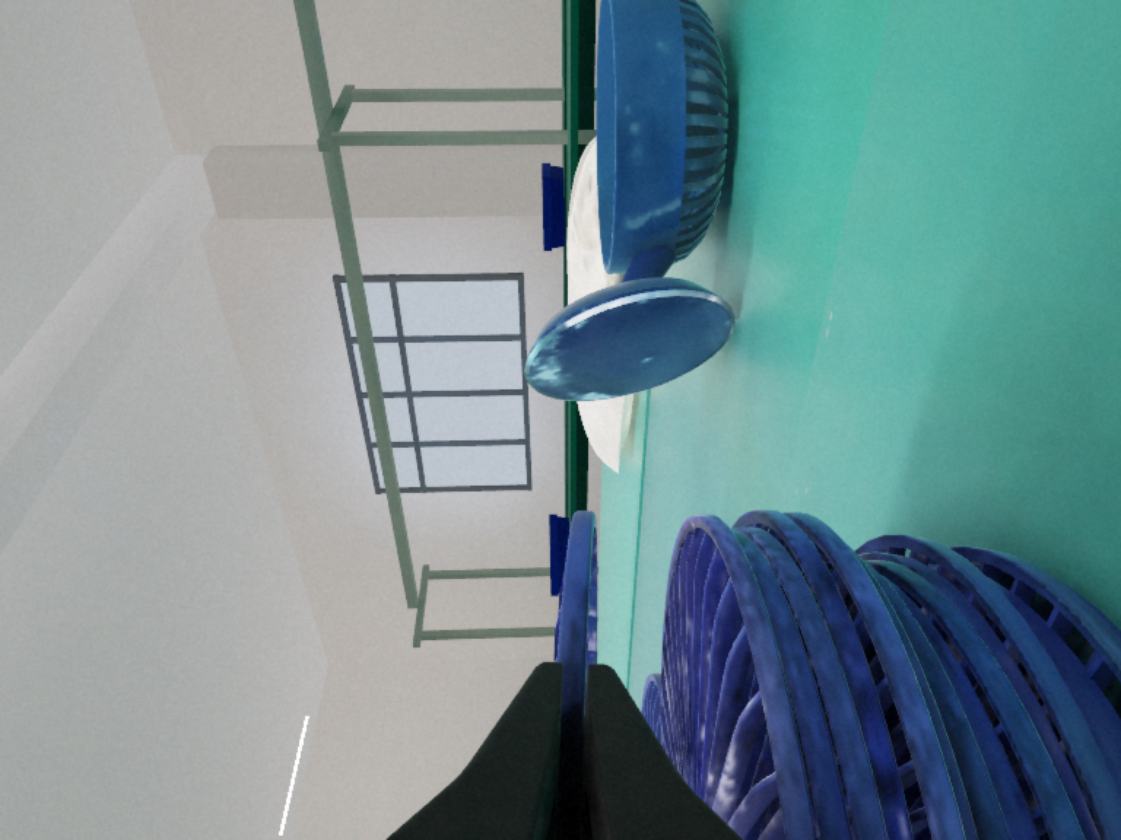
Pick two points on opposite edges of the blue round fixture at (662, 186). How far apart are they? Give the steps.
Actual span ~ 18.8 cm
Edges: (619, 396), (700, 6)
Span in the image = sqrt((700 - 619)**2 + (396 - 6)**2) = 398 px
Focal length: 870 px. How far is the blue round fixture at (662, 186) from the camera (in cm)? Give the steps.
Distance = focal length * actual span / span in the image = 870 * 18.8 / 398 = 41.1 cm
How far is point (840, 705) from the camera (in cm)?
12.2
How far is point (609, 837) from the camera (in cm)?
6.9
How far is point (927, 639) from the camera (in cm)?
13.6
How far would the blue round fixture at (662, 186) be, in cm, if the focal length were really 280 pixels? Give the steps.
Distance = focal length * actual span / span in the image = 280 * 18.8 / 398 = 13.2 cm
